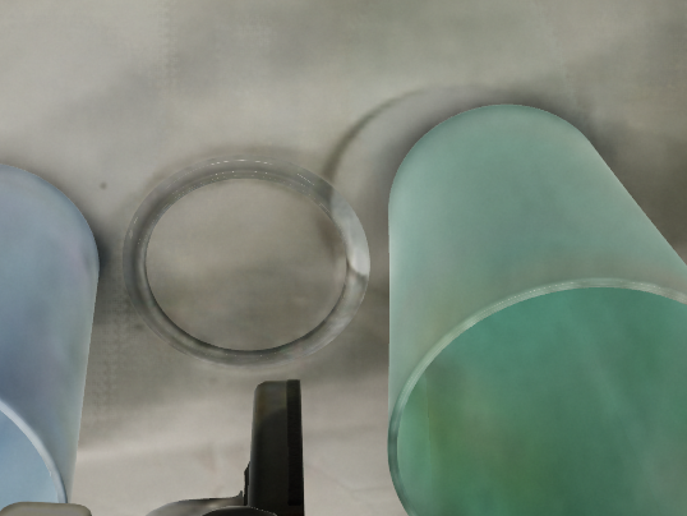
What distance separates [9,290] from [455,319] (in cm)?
6.5

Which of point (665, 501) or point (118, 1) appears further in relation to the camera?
point (118, 1)

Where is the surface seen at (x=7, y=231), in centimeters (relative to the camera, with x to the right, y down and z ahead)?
(-5.2, -0.4, 17.7)

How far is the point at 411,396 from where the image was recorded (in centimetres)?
17.2

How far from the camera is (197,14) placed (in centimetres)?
18.6

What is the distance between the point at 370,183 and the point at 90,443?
78mm

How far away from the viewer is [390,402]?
0.150 m

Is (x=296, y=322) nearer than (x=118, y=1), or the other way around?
(x=118, y=1)

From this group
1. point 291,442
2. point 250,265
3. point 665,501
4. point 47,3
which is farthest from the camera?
point 250,265

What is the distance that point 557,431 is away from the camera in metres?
0.183

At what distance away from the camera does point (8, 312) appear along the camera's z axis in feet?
0.522

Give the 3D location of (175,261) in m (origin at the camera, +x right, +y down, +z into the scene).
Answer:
(-0.030, 0.001, 0.209)

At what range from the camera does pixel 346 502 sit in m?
0.239

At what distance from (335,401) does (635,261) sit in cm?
9.5

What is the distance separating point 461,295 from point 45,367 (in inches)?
2.28

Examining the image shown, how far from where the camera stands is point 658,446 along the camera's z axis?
17.0cm

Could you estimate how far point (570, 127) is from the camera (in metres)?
0.194
